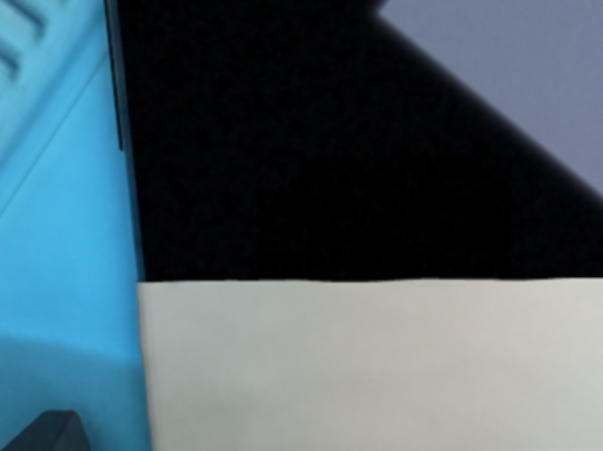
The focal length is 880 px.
> Which way is the surface at (551, 66) from the fingertips, left or right, and how far in inches? Use signs: + is left.
-0.8
> What's the approach distance from the fingertips to the surface at (551, 66) in inches?
0.9
> Robot, how far are your fingertips from the surface at (66, 171) in inches?
2.3
